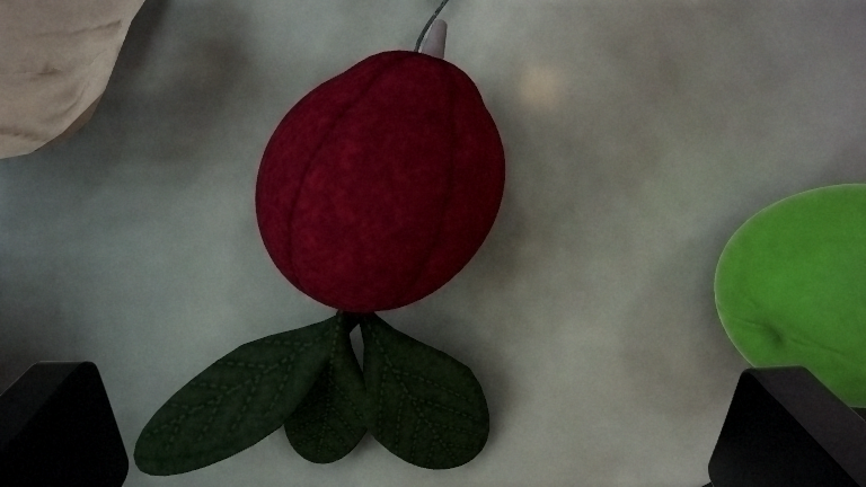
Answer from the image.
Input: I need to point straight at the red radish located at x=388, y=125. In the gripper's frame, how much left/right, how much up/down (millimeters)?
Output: 9 millimeters left, then 30 millimeters up
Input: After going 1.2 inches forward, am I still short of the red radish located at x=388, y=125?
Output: yes
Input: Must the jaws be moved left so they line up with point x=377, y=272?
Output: yes
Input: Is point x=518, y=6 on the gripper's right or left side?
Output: right
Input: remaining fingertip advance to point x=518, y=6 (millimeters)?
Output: 126 millimeters
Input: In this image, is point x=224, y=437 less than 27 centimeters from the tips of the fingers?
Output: yes
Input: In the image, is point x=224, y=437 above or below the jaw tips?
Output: below
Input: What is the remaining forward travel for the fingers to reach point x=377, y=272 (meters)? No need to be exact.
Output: 0.04 meters
